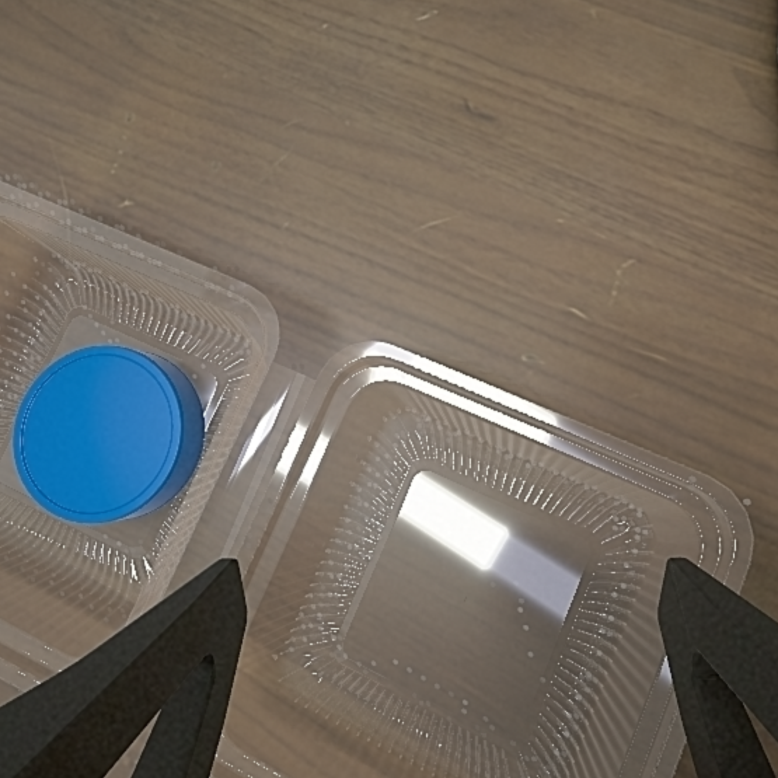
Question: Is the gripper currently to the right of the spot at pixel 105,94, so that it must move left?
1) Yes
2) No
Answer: 1) Yes

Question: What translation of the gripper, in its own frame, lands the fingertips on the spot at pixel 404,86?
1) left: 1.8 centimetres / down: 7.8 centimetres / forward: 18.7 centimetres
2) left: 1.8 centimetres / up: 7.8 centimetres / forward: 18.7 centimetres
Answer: 2) left: 1.8 centimetres / up: 7.8 centimetres / forward: 18.7 centimetres

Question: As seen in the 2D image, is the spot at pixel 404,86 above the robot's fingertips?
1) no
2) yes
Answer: 2) yes

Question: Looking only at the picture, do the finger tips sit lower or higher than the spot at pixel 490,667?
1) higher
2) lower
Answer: 1) higher

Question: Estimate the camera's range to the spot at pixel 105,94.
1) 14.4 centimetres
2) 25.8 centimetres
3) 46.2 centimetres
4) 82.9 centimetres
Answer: 2) 25.8 centimetres

